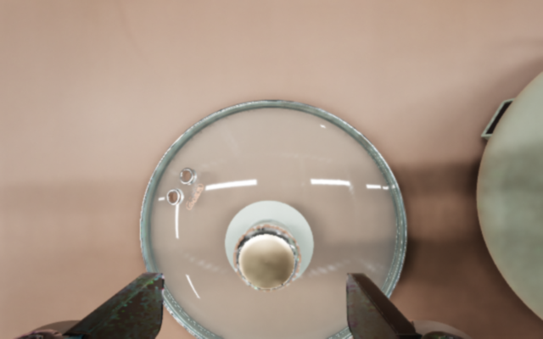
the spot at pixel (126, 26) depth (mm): 212
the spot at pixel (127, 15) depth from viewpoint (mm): 211
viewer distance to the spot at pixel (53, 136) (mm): 220
